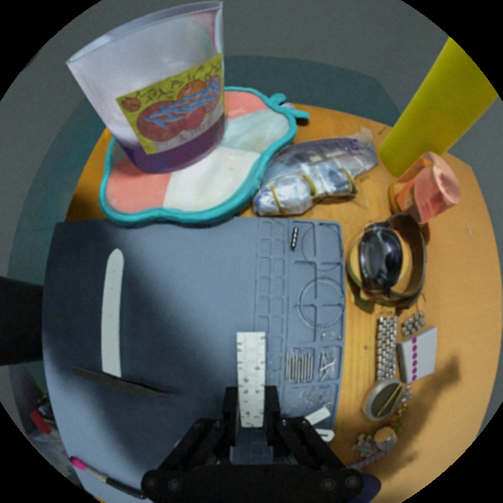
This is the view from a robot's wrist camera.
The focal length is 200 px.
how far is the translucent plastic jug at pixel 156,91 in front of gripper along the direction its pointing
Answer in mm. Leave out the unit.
9
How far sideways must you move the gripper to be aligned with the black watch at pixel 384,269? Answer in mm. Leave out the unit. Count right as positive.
+84
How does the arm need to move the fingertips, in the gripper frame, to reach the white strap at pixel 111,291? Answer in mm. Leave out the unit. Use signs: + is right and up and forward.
[-105, +51, +33]
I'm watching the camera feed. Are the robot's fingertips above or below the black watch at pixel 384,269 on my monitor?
below
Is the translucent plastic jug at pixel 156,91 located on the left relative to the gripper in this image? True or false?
true
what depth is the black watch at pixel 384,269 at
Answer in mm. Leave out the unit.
108
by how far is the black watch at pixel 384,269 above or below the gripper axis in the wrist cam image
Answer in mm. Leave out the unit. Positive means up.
+73
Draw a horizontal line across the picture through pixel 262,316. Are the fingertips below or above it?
below
